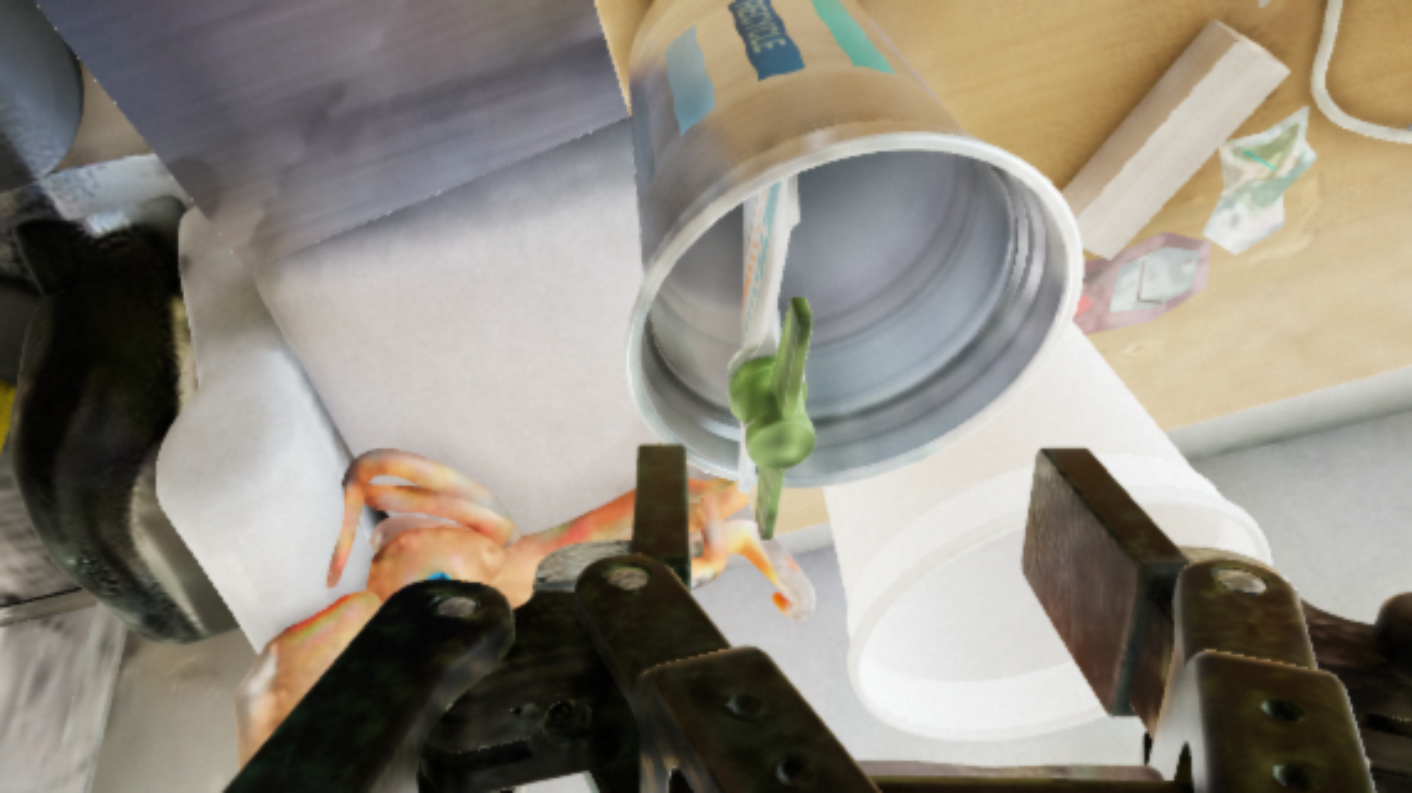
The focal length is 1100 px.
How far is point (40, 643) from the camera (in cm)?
185.1
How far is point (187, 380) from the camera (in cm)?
126.2
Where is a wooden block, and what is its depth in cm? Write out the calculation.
Position in the image: (1172, 132)
Edges: (1134, 109), (1196, 168)
Size in pixels = sqrt((1196 - 1134)^2 + (168 - 109)^2) = 86 px
True size ≈ 2.8 cm
Distance from the camera = focal length * true size / size in pixels = 1100 * 2.8 / 86 = 35.8 cm
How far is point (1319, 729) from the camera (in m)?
0.09
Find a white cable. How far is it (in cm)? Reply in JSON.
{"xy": [1331, 28], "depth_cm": 33.2}
